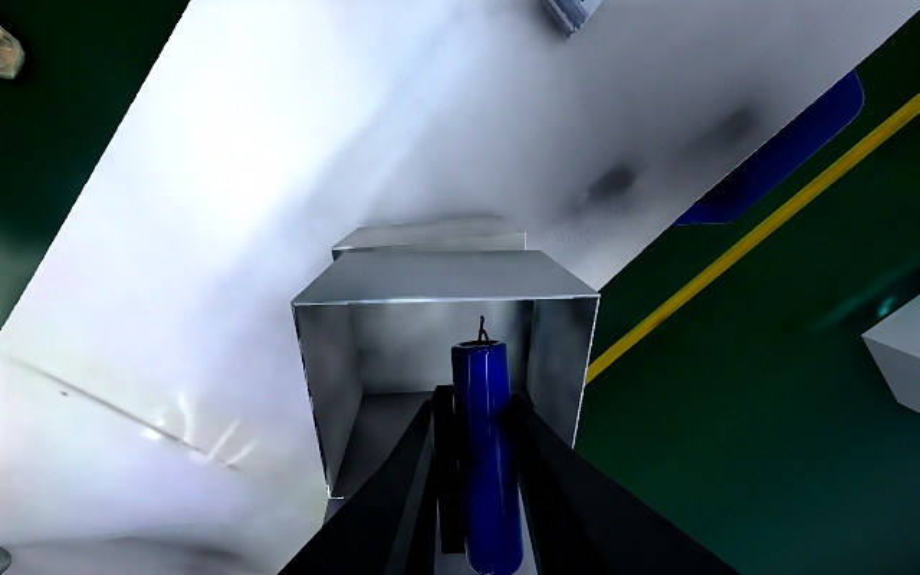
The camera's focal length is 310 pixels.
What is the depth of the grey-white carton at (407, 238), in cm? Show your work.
Physical size ≈ 10.4 cm
Edge pixels: (336, 243), (526, 231)
Size in the image = sqrt((526 - 336)^2 + (243 - 231)^2) = 190 px
Depth = focal length * physical size / size in the image = 310 * 10.4 / 190 = 17.0 cm
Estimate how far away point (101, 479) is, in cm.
27.9
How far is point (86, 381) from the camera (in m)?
0.24
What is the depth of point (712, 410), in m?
1.33
